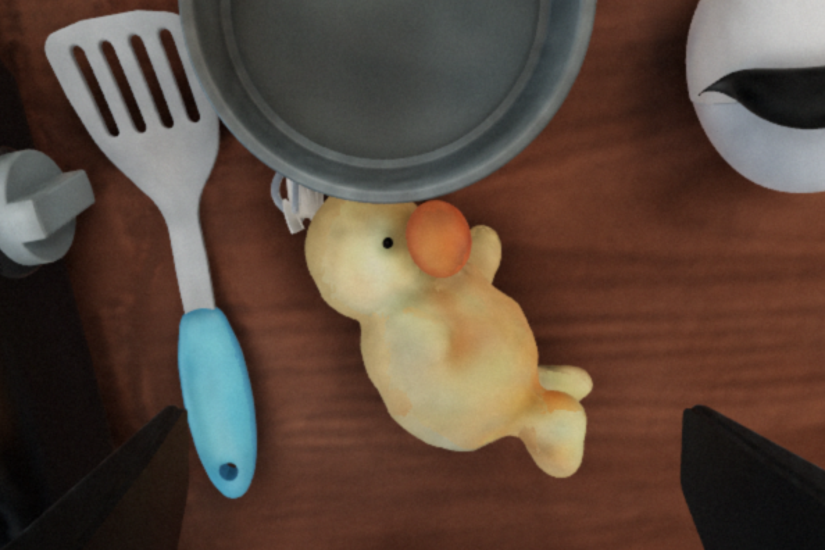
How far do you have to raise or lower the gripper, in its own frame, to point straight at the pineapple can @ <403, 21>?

Up 6.2 cm.

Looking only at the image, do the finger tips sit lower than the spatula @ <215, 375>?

Yes.

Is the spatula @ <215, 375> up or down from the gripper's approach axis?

Down.

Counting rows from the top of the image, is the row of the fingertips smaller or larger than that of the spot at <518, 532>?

Smaller.

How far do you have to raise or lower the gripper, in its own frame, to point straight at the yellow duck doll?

Up 1.1 cm.

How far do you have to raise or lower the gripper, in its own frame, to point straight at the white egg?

Up 6.0 cm.

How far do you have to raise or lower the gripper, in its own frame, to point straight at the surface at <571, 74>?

Up 5.2 cm.

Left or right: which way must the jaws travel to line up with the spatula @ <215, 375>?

Left.

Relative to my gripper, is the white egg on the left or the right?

Right.

